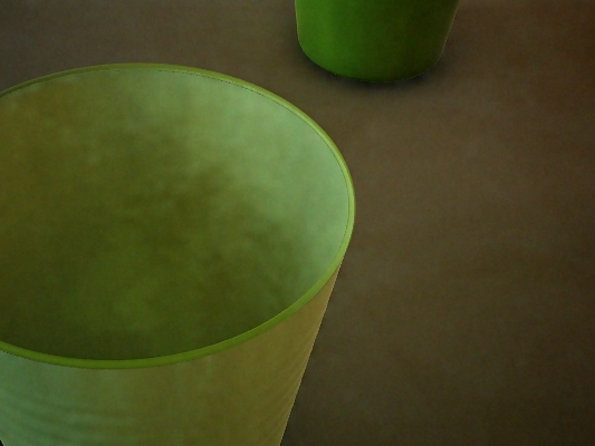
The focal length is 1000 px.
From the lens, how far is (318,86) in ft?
1.114

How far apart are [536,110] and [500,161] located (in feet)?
0.106

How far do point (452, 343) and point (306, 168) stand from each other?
0.087 meters

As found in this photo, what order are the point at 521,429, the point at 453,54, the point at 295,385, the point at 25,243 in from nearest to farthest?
the point at 295,385
the point at 25,243
the point at 521,429
the point at 453,54

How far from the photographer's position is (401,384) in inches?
9.77

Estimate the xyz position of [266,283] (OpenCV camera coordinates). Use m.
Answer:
(-0.007, 0.013, 0.215)

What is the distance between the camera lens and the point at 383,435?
0.776 ft

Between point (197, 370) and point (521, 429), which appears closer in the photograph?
point (197, 370)

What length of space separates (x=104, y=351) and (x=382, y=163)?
11.5 centimetres

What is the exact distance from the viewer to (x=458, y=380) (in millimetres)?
250

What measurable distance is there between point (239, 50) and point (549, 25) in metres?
0.119

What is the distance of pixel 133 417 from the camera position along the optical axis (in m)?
0.155

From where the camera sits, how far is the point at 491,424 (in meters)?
0.241

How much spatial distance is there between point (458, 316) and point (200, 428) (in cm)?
11.9

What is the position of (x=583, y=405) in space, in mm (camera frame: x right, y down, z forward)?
(70, 45, 246)

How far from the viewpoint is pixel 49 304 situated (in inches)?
8.60

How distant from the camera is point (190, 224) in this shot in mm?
219

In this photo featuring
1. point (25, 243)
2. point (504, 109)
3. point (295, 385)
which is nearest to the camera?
point (295, 385)

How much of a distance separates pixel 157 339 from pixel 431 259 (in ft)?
0.277

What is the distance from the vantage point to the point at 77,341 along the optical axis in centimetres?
22.9

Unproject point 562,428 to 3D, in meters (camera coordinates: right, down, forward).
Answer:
(0.064, 0.050, 0.241)

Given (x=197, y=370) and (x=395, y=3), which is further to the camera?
(x=395, y=3)

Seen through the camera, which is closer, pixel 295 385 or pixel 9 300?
pixel 295 385
